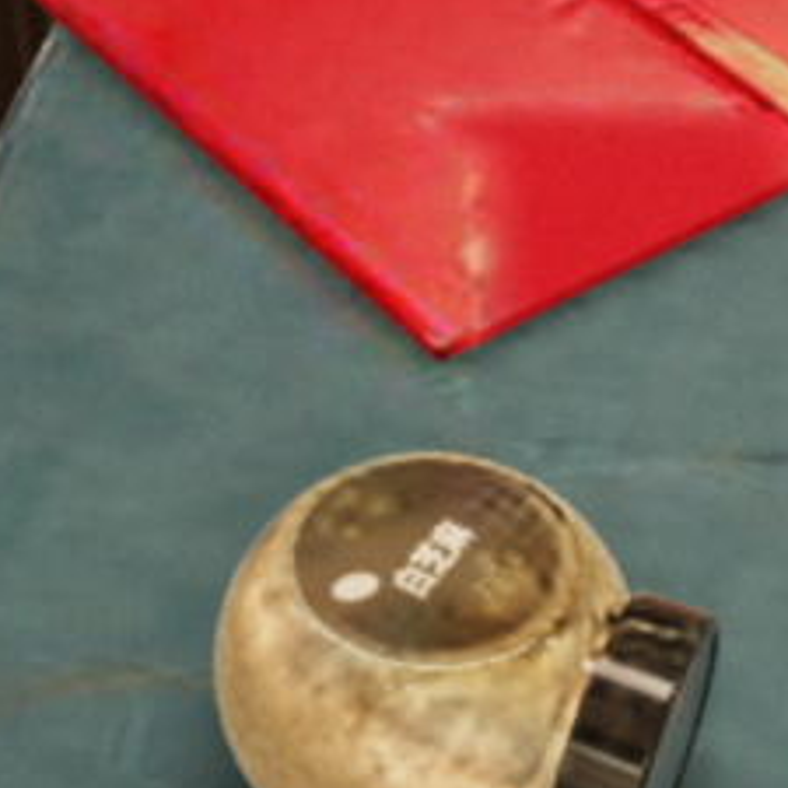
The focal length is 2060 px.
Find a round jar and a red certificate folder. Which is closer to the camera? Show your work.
Round jar: pixel (386, 677), depth ≈ 41.4 cm
Red certificate folder: pixel (544, 43), depth ≈ 68.1 cm
Depths: 41.4 < 68.1
Closer: round jar
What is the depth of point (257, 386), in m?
0.567
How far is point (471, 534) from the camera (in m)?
0.440
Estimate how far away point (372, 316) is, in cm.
59.1
